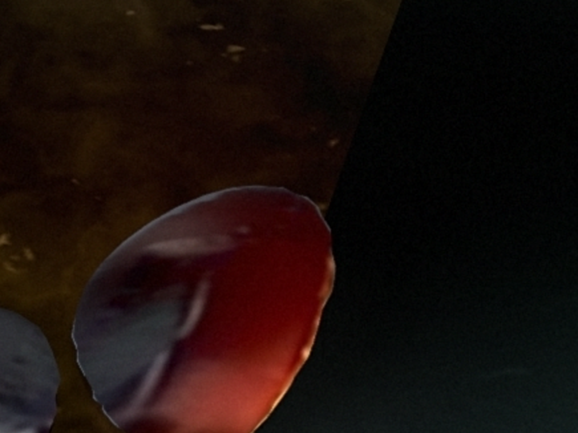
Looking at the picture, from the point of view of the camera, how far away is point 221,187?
2.418 feet

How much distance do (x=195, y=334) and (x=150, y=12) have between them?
286 millimetres

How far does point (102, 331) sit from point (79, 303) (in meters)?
0.04

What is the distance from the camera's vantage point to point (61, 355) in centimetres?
66.5

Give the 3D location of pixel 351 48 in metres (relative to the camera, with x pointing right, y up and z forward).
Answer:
(0.041, 0.110, 0.811)

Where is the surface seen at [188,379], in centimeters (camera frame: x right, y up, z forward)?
(-4.9, -7.9, 59.6)

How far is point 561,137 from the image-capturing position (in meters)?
0.77

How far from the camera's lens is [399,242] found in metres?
0.72

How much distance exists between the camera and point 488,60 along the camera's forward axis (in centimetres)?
80.6

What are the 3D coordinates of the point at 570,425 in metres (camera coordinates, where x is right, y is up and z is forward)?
(0.153, -0.113, 0.654)

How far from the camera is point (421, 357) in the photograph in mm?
672

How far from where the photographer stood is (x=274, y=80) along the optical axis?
789mm

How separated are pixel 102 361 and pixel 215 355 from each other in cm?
6.8

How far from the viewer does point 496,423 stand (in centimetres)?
65.2

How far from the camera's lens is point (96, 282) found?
666 mm
